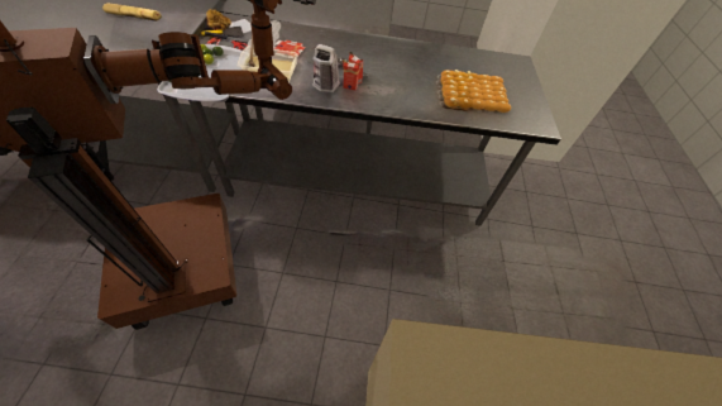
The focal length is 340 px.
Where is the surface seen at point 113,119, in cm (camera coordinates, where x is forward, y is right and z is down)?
(115.8, -81.3, -27.6)

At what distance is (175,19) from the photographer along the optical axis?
1925 millimetres

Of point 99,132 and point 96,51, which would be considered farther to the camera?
point 99,132

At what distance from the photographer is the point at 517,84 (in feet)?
6.20

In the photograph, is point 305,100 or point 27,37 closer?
point 27,37

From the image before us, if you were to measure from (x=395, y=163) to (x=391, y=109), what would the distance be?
0.80 meters

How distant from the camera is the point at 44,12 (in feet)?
6.12

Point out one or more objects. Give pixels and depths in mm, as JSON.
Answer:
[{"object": "box grater", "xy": [326, 66], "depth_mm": 1612}]

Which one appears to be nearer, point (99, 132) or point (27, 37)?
point (27, 37)

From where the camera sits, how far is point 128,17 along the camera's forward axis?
190.1 cm

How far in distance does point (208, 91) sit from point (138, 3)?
0.89 meters

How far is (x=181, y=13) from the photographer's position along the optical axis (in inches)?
77.59

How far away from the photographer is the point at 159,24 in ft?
6.17

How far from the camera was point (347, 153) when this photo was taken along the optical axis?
2.46 metres

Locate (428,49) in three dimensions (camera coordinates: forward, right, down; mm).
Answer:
(2031, 411, -922)

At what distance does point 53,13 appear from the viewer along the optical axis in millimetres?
1864

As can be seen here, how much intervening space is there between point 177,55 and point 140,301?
1.19m

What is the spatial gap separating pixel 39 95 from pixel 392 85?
4.499 ft
